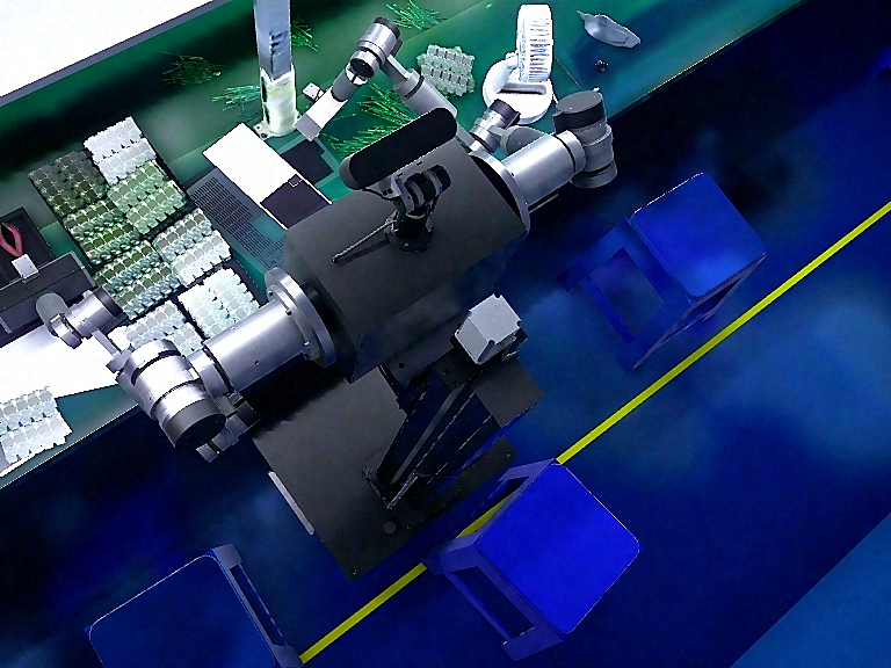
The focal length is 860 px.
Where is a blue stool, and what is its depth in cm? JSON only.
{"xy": [197, 614], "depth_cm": 173.1}
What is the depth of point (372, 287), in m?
1.13
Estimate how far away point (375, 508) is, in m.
1.99
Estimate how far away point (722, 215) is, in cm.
226.2
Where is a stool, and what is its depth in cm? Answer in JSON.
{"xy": [565, 524], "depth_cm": 191.9}
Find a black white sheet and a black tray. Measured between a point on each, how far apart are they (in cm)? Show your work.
Black white sheet: at (274, 198), depth ≈ 174.0 cm
Black tray: at (190, 320), depth ≈ 161.9 cm
Gap in the image plane ≈ 28.3 cm
Depth gap = 174.0 − 161.9 = 12.1 cm
Total distance = √(gap in the image plane² + depth gap²) = √(28.3² + 12.1²) = 30.8 cm
